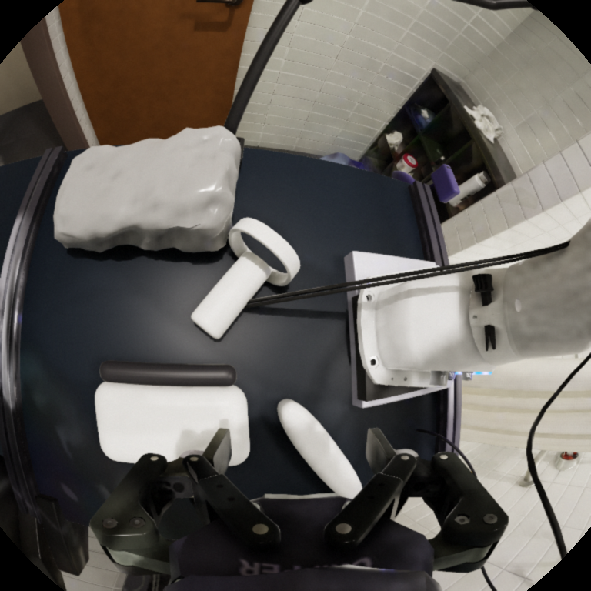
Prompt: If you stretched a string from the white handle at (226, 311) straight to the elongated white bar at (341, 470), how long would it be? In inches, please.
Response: Best guess: 9.4 inches.

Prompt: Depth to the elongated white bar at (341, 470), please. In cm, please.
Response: It's roughly 26.4 centimeters from the lens.

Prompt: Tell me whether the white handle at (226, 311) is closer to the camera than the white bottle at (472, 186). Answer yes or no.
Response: yes

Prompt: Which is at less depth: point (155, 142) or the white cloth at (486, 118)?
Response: Should be point (155, 142).

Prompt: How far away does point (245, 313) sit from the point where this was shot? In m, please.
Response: About 0.312 meters from the camera.

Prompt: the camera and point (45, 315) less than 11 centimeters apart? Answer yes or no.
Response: no

